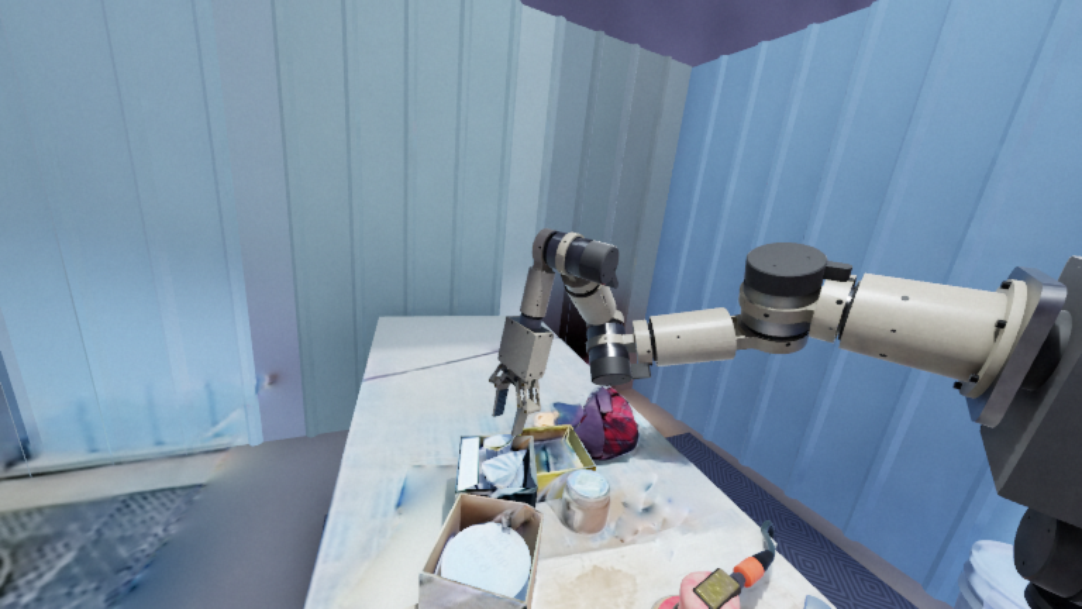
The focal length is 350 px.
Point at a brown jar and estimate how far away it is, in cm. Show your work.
Position in the image: (591, 526)
Opposite edges: (560, 508), (606, 519)
Span in pixels = sqrt((606 - 560)^2 + (519 - 508)^2) = 47 px
Real span ≈ 8.2 cm
Distance from the camera = focal length * real span / span in pixels = 350 * 8.2 / 47 = 61.1 cm
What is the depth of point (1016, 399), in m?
0.448
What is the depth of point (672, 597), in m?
0.505
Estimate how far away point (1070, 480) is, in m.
0.373
